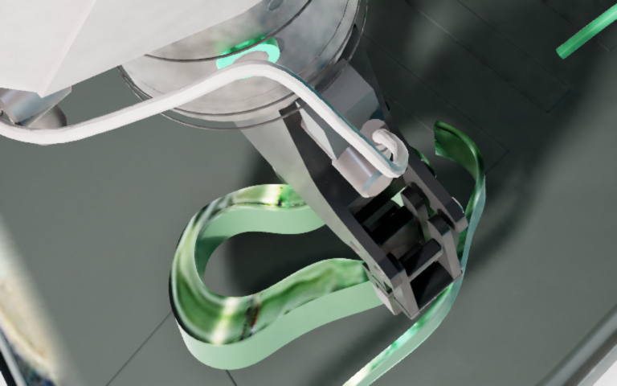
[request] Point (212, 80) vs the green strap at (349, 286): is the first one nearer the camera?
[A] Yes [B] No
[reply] A
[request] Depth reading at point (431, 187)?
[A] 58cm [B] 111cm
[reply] A
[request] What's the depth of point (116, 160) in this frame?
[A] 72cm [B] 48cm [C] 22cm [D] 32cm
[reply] A
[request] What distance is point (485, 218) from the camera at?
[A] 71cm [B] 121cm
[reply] A
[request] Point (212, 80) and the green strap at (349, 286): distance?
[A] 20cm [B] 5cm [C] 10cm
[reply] A
